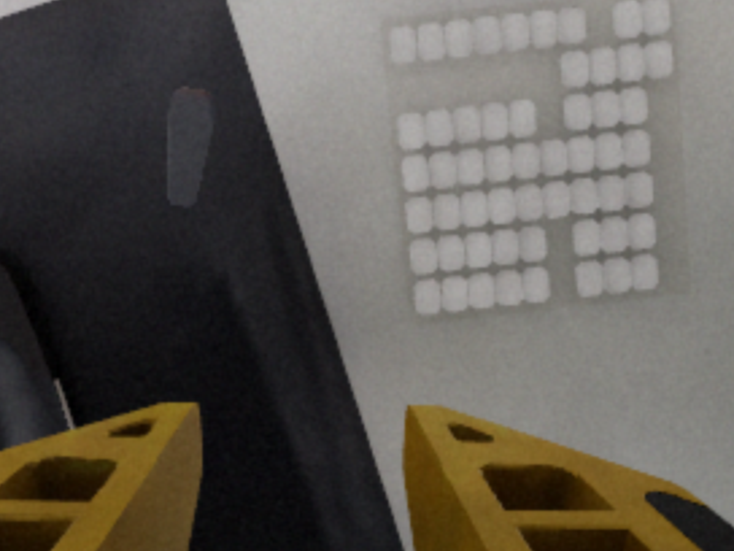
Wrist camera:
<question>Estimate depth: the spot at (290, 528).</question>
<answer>around 18.3 centimeters</answer>
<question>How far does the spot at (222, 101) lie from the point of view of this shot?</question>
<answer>around 15.4 centimeters</answer>
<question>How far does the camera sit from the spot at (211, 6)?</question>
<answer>around 14.8 centimeters</answer>
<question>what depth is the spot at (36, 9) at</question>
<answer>around 14.3 centimeters</answer>
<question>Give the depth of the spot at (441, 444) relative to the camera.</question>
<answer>around 8.2 centimeters</answer>
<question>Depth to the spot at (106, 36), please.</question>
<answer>around 14.7 centimeters</answer>
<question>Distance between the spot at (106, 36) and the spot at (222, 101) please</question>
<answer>around 3.5 centimeters</answer>
